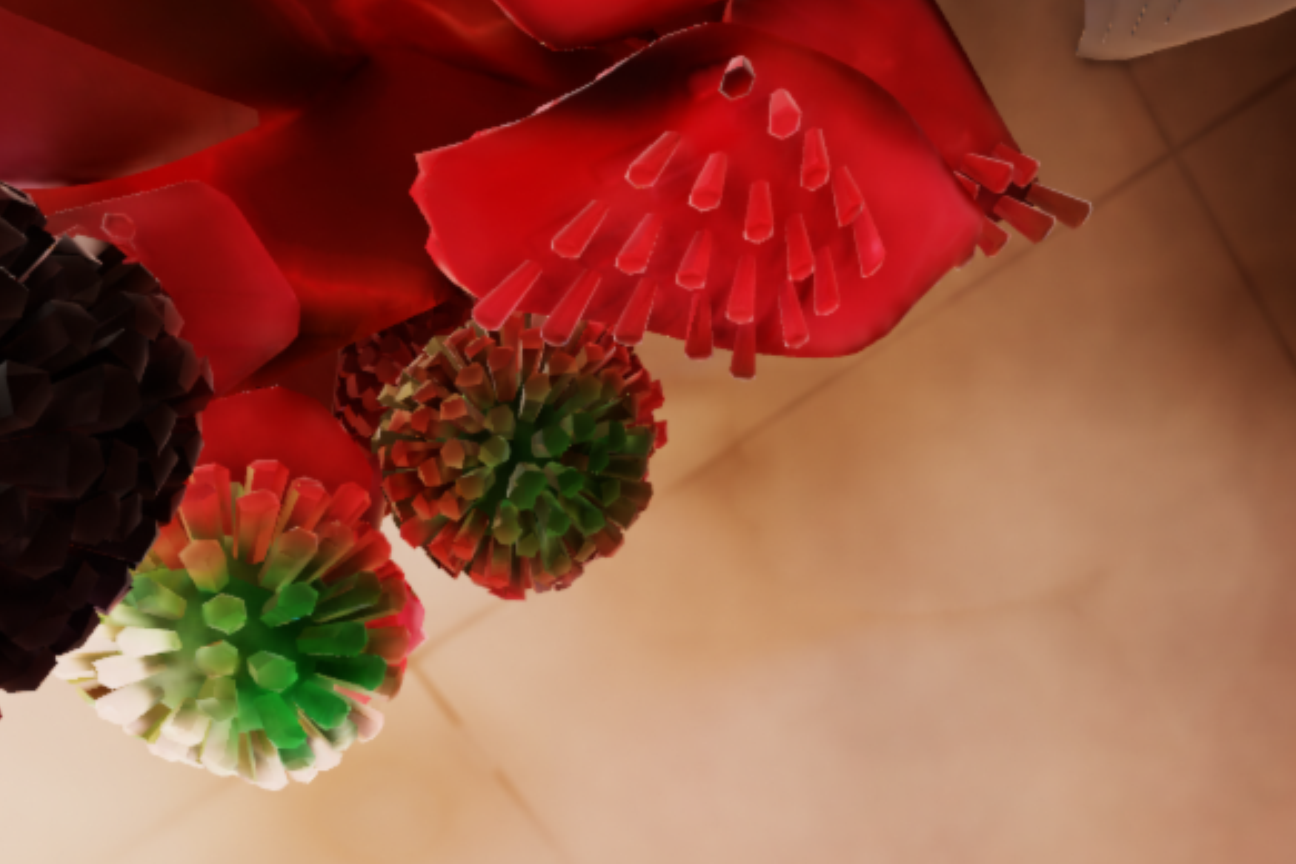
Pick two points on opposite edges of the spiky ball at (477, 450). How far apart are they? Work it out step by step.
Actual size ≈ 8.9 cm
Endpoints: (373, 436), (649, 473)
Size in the image = √((649 - 373)² + (473 - 436)²) = 278 px
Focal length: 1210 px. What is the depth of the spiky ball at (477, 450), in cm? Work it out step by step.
Distance from the camera = focal length · actual size / size in the image = 1210 · 8.9 / 278 = 38.7 cm
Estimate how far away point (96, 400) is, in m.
0.235
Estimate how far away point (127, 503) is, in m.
0.251
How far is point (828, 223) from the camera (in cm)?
31.1
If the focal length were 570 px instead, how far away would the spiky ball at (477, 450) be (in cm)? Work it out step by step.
Distance from the camera = focal length · actual size / size in the image = 570 · 8.9 / 278 = 18.2 cm
